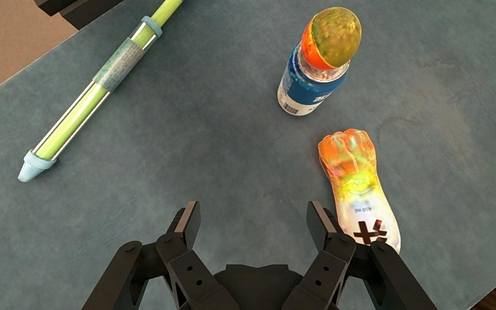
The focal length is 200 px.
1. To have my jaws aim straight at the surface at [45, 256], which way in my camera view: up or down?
down
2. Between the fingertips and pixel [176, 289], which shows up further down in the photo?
pixel [176, 289]
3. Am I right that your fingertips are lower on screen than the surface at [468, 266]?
no
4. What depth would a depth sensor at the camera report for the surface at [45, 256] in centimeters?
29.6
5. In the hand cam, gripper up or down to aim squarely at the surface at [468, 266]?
down
